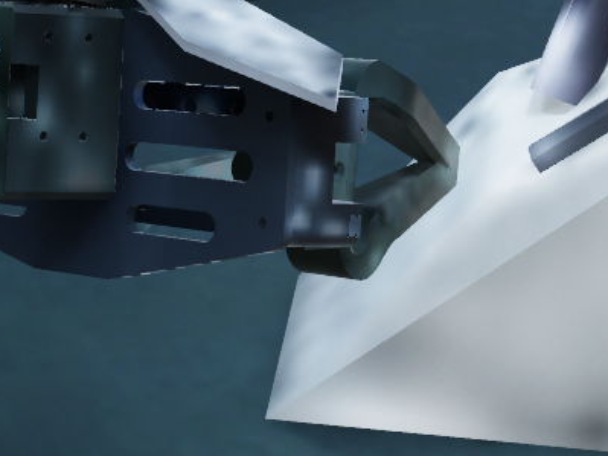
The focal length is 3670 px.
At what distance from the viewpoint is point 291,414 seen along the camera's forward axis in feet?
3.62

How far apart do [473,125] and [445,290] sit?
68mm

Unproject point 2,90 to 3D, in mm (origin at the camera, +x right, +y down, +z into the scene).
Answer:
(-70, -32, 856)

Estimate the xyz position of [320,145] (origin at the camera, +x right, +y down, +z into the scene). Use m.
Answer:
(0.004, -0.019, 0.845)

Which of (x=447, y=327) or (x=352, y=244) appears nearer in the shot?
(x=352, y=244)

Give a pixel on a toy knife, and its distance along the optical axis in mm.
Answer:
(582,41), 1072 mm

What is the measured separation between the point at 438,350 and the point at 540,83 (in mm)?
84

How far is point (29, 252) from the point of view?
90.6 cm

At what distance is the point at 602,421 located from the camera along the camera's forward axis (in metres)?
1.08

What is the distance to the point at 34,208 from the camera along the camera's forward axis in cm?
90.4

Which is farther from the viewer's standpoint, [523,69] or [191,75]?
[523,69]

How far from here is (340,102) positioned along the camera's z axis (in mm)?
848

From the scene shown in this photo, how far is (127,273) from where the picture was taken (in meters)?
0.88

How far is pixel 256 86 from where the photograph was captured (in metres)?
0.85

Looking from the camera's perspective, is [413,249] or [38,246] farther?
[413,249]

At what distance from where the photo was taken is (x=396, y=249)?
1103 millimetres

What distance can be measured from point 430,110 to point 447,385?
18.9 centimetres

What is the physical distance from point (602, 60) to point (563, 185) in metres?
0.05
